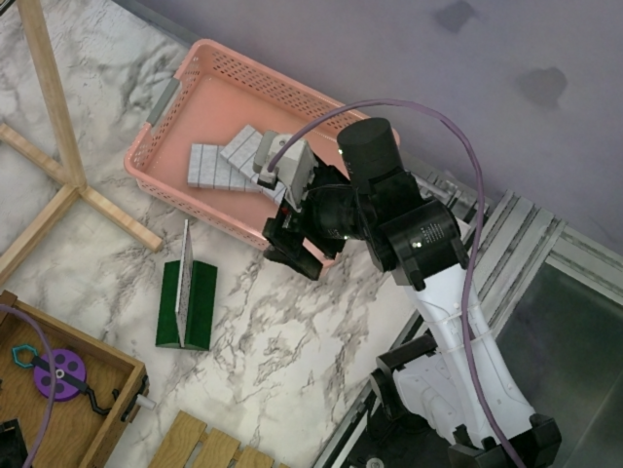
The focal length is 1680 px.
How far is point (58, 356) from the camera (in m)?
2.031
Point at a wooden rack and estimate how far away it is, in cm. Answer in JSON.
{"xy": [50, 218], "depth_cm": 212.6}
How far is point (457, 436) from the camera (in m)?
1.740
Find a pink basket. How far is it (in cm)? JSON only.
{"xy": [205, 115], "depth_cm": 222.0}
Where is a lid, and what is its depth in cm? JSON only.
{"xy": [188, 427], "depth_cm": 206.0}
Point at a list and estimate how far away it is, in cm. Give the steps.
Position in the image: (182, 279)
Endpoints: (179, 333), (189, 232)
Apparent size = sqrt((189 - 179)**2 + (333 - 232)**2) = 101 px
Actual size ~ 12.2 cm
Distance from the camera = focal length * actual size / apparent size = 1680 * 12.2 / 101 = 202.9 cm
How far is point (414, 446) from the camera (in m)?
2.053
